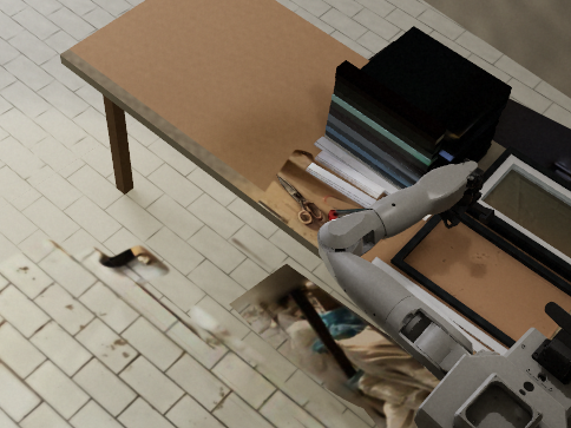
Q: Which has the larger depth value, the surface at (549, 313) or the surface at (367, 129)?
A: the surface at (367, 129)
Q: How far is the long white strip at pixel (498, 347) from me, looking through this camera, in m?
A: 2.75 m
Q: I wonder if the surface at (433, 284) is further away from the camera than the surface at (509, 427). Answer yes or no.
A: yes
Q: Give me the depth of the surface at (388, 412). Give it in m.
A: 3.30 m
